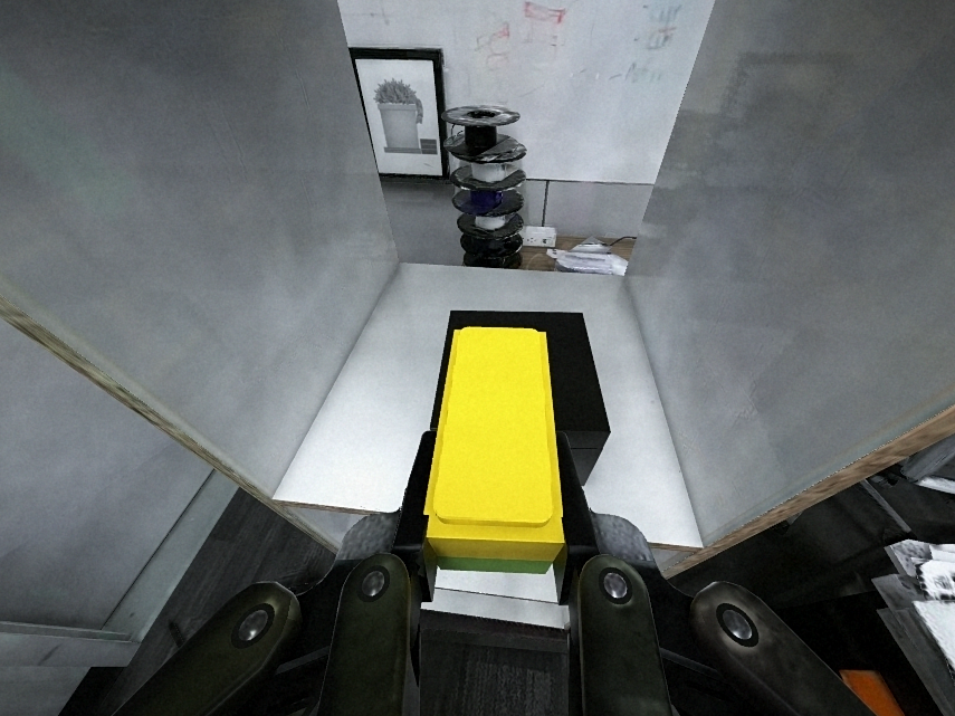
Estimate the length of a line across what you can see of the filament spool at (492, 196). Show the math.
Physical span ≈ 20.7 cm
Endpoints: (454, 193), (523, 200)
Apparent span = √((523 − 454)² + (200 − 193)²) = 69 px
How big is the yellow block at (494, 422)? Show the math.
Physical span ≈ 6.3 cm
Endpoints: (494, 327), (494, 558)
Apparent span = 558 − 327 = 231 px
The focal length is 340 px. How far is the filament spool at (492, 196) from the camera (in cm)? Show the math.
Depth = focal length × physical span / apparent span = 340 × 20.7 / 69 = 102.0 cm
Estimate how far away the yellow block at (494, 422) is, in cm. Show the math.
Depth = focal length × physical span / apparent span = 340 × 6.3 / 231 = 9.3 cm
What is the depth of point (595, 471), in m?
0.245
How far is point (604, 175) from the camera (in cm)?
108.4
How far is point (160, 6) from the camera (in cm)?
14.3
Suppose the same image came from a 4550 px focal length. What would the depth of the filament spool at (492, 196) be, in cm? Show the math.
Depth = focal length × physical span / apparent span = 4550 × 20.7 / 69 = 1365.0 cm
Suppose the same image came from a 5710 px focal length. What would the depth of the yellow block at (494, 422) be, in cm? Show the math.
Depth = focal length × physical span / apparent span = 5710 × 6.3 / 231 = 155.7 cm
